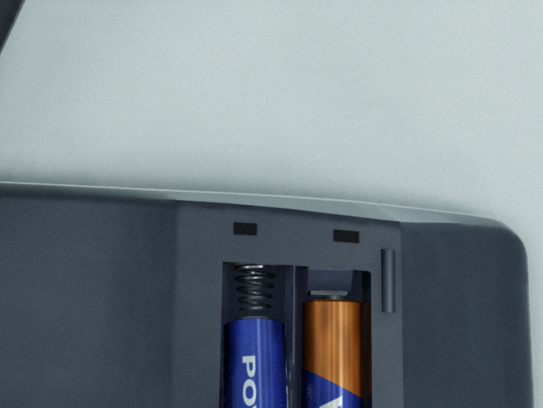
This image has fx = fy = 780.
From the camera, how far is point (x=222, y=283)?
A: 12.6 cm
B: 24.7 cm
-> A
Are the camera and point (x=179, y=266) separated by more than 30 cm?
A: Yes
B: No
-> B
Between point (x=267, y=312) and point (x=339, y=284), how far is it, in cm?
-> 1.5 cm
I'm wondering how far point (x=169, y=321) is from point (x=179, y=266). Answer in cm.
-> 0.9 cm
